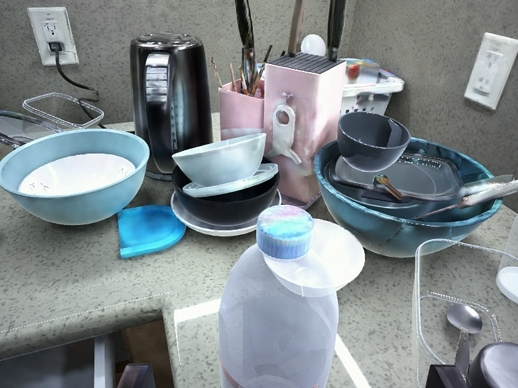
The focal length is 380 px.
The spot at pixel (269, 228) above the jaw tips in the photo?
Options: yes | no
yes

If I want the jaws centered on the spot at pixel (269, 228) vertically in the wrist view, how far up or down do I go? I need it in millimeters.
Up: 7 millimeters

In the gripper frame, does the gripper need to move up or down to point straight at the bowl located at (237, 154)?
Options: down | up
down

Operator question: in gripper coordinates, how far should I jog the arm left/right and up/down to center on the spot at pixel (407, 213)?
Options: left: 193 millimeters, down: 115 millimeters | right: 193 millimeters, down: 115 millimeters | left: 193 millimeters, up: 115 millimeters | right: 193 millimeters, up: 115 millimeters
right: 193 millimeters, down: 115 millimeters

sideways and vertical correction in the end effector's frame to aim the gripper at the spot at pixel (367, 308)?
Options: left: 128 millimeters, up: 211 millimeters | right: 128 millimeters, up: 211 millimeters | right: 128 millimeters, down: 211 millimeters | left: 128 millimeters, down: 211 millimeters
right: 128 millimeters, down: 211 millimeters

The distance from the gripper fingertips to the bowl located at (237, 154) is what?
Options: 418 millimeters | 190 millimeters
418 millimeters

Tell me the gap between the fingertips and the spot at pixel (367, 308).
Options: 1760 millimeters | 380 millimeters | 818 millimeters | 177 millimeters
380 millimeters

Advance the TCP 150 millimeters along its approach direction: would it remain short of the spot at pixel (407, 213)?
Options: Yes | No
Yes

